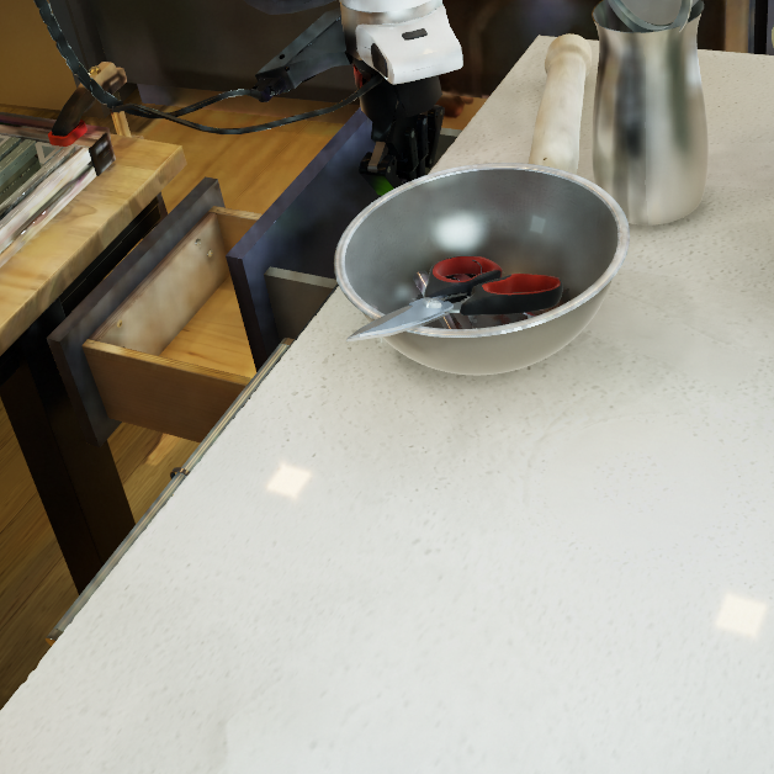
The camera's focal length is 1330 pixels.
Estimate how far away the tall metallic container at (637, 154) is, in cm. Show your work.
Physical size: about 8.0 cm
Edges: (593, 111), (706, 111)
Size in pixels = 706 - 593 = 113 px
Depth = focal length * physical size / size in pixels = 1330 * 8.0 / 113 = 94.2 cm
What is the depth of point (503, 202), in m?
0.981
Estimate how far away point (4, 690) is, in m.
1.943
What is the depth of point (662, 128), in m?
0.951
